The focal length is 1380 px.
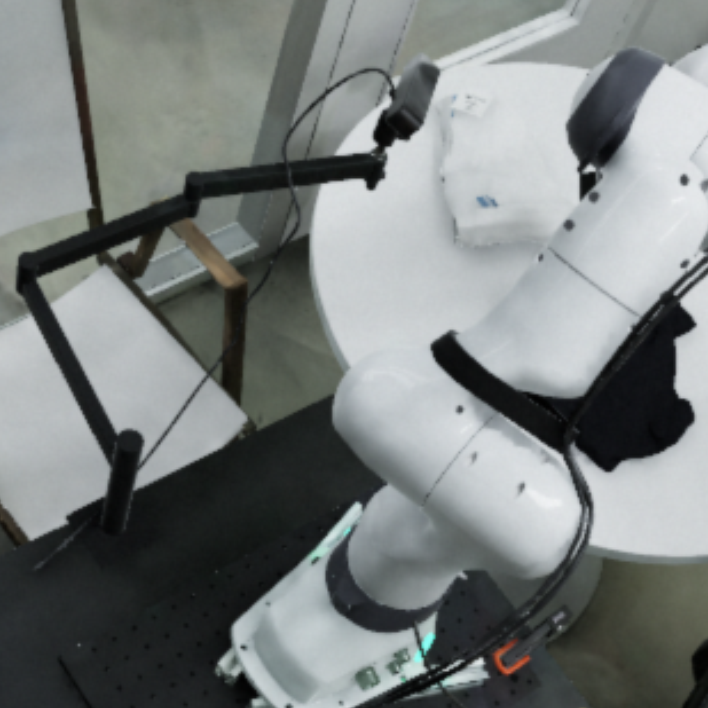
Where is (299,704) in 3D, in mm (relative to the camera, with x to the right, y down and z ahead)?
(-57, 363, 1396)

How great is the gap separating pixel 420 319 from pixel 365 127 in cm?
35.5

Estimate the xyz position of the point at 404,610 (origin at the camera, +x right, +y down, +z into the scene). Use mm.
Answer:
(50, 253, 1343)

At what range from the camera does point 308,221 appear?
2.913m

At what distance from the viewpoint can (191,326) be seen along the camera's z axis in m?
2.745

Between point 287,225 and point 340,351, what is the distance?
40.17 inches

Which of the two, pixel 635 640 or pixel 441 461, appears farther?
pixel 635 640

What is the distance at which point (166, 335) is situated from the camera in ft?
7.160

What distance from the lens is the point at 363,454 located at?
1.213 m

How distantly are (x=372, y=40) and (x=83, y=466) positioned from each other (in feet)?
3.282

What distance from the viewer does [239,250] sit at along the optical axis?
2.823 m

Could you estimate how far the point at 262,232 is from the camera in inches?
110.84

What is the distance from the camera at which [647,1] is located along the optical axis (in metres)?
3.208

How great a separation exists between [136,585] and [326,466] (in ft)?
0.929

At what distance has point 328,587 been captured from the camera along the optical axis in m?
1.372

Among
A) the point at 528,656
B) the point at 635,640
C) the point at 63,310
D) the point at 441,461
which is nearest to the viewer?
the point at 441,461
